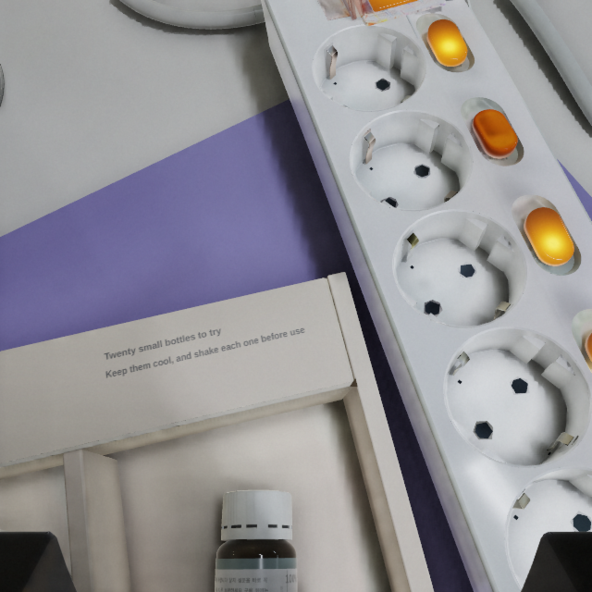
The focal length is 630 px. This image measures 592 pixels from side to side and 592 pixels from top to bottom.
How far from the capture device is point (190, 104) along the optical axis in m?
0.277

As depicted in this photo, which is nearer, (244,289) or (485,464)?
(485,464)

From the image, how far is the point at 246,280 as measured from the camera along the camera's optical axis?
240 mm

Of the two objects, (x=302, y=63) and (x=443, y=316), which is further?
(x=302, y=63)

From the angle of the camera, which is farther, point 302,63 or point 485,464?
point 302,63

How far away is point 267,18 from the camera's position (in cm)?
25.0

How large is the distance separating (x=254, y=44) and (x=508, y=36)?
0.115 meters

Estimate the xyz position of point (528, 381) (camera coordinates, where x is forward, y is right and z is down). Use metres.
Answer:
(0.195, 0.073, 0.027)

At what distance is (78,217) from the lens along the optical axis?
25.5cm

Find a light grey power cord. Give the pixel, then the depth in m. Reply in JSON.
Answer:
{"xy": [578, 90], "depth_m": 0.257}

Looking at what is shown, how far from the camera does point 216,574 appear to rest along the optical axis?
0.592 ft

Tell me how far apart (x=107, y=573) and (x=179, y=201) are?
14.0cm

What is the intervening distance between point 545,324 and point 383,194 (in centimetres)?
7.4

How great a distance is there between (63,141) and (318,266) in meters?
0.129

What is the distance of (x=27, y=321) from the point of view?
239mm

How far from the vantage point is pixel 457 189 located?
0.733 ft

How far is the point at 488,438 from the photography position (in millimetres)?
189

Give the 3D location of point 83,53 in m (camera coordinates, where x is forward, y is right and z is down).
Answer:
(0.293, -0.100, -0.114)
